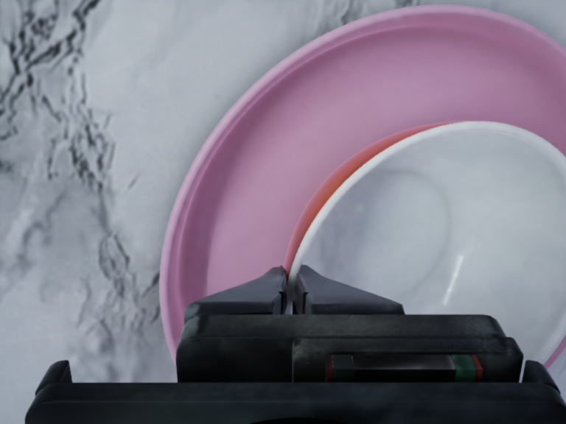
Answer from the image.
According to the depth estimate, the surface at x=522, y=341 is 24.4 centimetres from the camera.
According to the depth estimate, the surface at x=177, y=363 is 13.2 centimetres from the camera.
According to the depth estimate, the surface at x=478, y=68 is 24.9 centimetres from the camera.
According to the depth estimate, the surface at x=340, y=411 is 11.4 centimetres from the camera.
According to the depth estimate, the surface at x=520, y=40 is 22.9 centimetres from the camera.
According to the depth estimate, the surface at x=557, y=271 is 23.8 centimetres from the camera.
